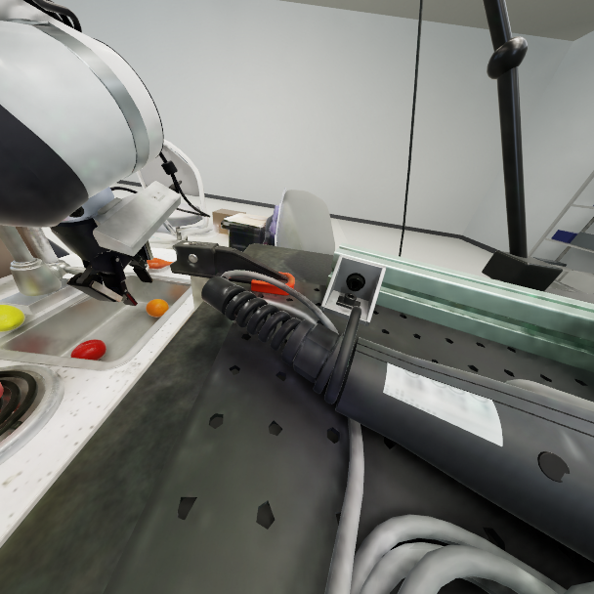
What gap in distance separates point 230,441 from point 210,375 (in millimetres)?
33

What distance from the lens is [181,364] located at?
0.117m

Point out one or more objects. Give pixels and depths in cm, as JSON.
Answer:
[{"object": "dark grey cylinder", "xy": [444, 422], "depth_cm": 6.8}, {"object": "coiled grey cable", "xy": [419, 585], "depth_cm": 4.9}, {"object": "tap spout", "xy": [23, 253], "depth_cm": 29.9}]

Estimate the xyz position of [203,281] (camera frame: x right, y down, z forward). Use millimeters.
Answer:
(-87, -15, 181)

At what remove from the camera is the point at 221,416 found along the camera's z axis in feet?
0.289

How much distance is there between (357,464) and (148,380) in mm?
108

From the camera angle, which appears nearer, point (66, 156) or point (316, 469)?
point (316, 469)

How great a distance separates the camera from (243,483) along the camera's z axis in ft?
0.230

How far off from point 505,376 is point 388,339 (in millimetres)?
73

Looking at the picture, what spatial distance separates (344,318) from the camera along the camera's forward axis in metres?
0.160

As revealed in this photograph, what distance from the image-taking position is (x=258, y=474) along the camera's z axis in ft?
0.238

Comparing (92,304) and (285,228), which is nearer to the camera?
(92,304)

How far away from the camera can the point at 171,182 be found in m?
1.425

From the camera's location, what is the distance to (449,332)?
0.549ft

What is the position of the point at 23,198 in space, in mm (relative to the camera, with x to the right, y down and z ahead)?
(-164, -59, 112)

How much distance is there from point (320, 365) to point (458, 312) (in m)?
0.156

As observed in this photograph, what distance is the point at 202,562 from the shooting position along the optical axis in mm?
55

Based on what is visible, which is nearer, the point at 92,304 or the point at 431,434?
the point at 431,434
